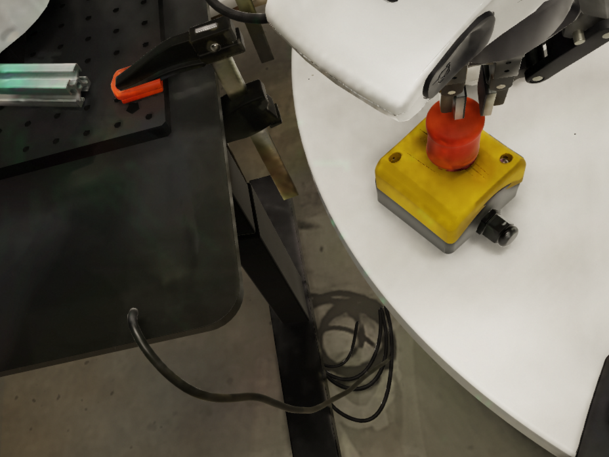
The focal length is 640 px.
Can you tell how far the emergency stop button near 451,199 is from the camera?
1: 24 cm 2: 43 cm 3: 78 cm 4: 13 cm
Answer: 2
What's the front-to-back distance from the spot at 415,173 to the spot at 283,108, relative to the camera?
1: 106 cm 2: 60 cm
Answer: 1
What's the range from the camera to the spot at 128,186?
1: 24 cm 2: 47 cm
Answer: 2
